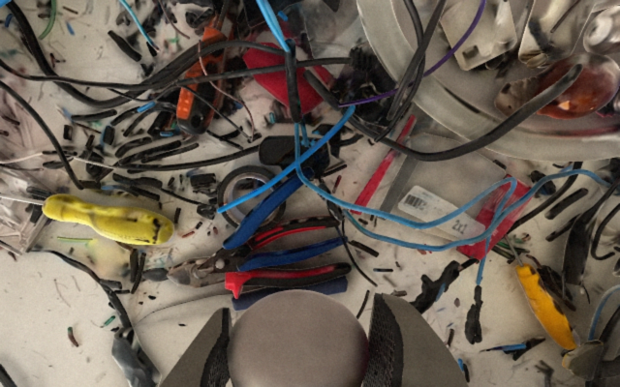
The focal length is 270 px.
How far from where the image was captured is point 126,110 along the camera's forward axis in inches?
8.77

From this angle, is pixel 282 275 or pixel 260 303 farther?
pixel 282 275

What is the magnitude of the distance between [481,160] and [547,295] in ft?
0.429

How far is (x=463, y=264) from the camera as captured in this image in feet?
0.782

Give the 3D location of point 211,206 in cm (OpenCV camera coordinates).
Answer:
(-8.5, 1.1, 22.9)

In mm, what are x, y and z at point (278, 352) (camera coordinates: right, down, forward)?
(-11, 54, 91)

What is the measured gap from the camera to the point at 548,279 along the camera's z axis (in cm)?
24.0

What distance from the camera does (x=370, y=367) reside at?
0.100 metres

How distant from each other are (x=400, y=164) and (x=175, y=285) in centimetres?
22.3

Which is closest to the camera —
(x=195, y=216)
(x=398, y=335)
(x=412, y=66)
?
(x=398, y=335)

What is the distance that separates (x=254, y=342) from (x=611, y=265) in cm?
33.6

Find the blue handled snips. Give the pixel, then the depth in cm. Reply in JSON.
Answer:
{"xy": [239, 251], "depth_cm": 21.4}

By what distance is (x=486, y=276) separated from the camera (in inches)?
9.63

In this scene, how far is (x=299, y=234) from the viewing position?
23.7 cm

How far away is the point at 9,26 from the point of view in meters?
0.214

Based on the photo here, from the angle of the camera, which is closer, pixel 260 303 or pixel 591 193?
pixel 260 303

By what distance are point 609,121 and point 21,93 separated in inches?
18.16

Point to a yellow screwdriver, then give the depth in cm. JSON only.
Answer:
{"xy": [156, 225], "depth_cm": 21.2}

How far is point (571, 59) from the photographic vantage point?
18.2 centimetres
